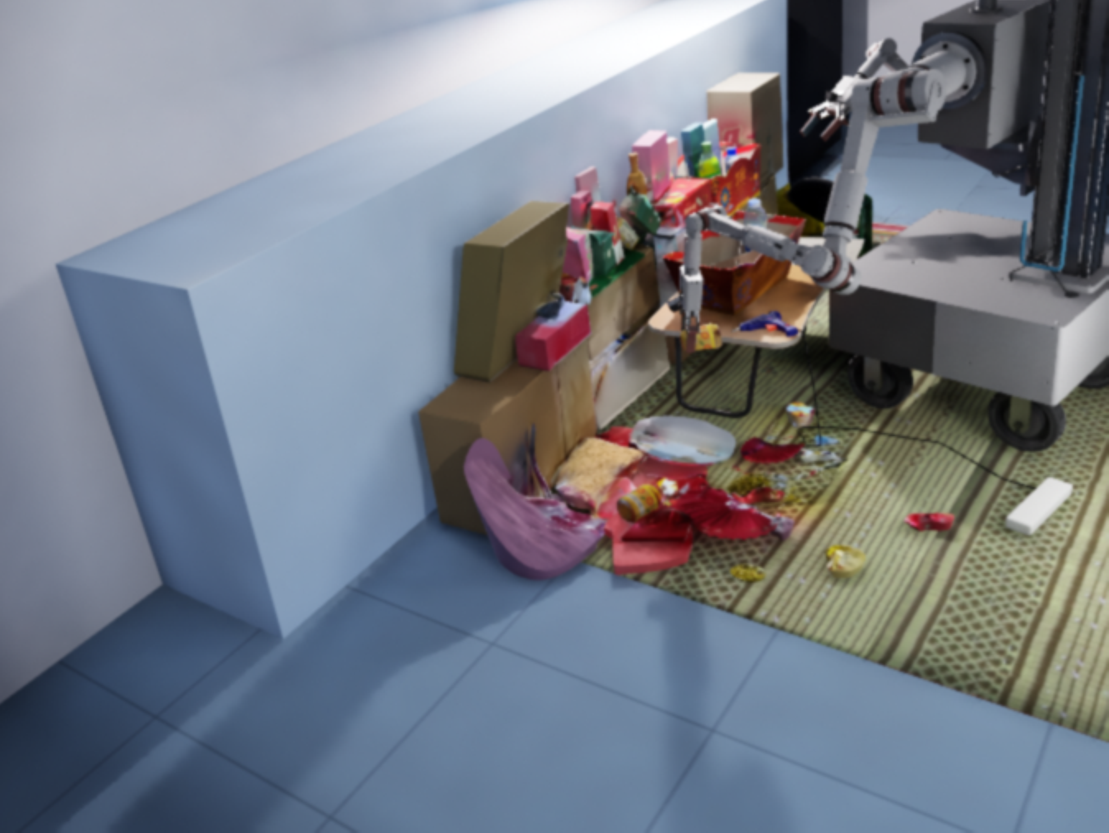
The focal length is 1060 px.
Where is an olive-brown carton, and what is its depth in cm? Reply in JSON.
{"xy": [514, 293], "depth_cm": 253.8}
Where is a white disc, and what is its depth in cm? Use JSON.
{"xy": [680, 432], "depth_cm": 280.9}
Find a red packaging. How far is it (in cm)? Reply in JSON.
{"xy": [662, 527], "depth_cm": 240.9}
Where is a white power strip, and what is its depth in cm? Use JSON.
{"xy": [1034, 507], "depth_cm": 231.8}
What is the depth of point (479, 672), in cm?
216.1
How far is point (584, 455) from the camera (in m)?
2.70
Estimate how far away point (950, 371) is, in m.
2.52
